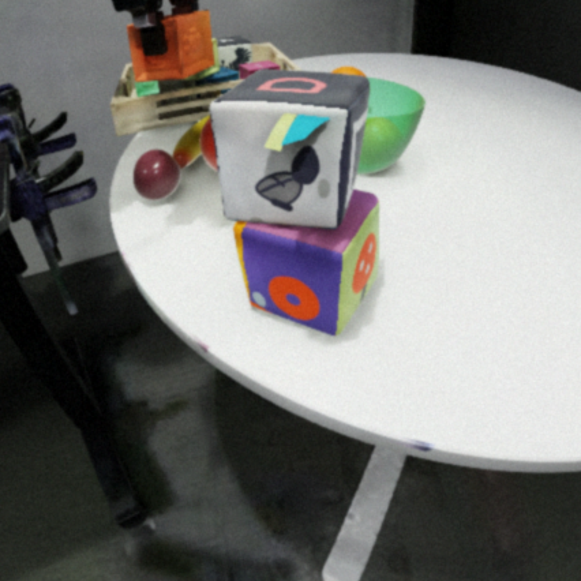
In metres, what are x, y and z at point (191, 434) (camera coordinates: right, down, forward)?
(-0.253, 0.362, 1.060)

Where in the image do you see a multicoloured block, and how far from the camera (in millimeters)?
(318,296), 284 millimeters

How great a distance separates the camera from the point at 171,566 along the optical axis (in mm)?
808

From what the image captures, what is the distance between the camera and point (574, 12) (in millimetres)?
874

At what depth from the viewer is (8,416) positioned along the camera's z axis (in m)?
1.09

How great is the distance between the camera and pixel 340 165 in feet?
0.76

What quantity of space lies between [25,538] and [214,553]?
0.48m

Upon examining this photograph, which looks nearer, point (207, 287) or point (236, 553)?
point (207, 287)

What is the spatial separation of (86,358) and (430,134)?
45.28 inches

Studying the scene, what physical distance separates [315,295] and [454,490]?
2.793 feet

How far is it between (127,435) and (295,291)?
3.134ft

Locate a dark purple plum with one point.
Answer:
(158,184)

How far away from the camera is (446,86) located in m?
0.74

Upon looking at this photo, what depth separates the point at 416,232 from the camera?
395mm

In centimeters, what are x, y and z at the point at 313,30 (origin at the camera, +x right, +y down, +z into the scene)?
(6.0, -87.2, 130.6)

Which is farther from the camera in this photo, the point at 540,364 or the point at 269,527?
the point at 269,527

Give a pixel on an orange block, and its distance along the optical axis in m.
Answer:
[184, 27], 0.316 m

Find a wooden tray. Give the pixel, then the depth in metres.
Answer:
(143, 113), 0.594 metres

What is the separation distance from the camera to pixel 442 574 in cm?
75.9

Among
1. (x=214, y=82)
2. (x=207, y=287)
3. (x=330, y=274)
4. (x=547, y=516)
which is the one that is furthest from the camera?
(x=547, y=516)

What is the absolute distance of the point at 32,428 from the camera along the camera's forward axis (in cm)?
106.1
